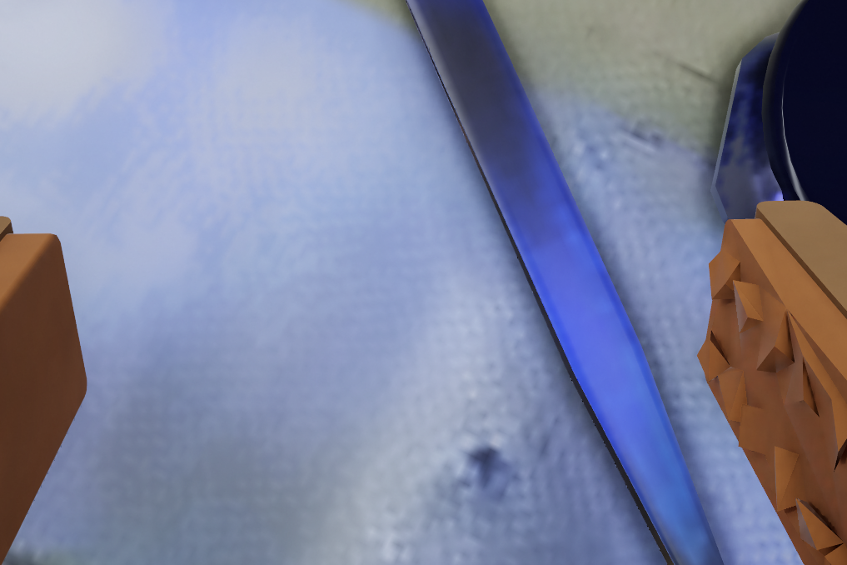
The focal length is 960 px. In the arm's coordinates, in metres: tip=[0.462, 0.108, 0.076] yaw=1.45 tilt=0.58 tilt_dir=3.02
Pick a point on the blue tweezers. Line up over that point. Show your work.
Blue tweezers: pixel (552, 252)
Where the gripper would land: (393, 342)
Gap right in the picture ≈ 0.022 m
Gap up in the picture ≈ 0.011 m
Picture right, in the arm's axes = (cos(yaw), sin(yaw)) = (cos(1.45), sin(1.45)) = (0.121, 0.993)
Picture up, in the arm's axes = (-sin(yaw), cos(yaw)) = (-0.993, 0.121)
Move = gap right × picture right + gap up × picture up = 0.022 × (0.121, 0.993) + 0.011 × (-0.993, 0.121) = (-0.008, 0.023) m
New position = tip + move = (0.462, 0.108) + (-0.008, 0.023) = (0.454, 0.131) m
Distance to move = √((-0.008)² + 0.023²) = 0.024 m
Lined up already (within 0.02 m)? 0.024 ≥ 0.02, so no
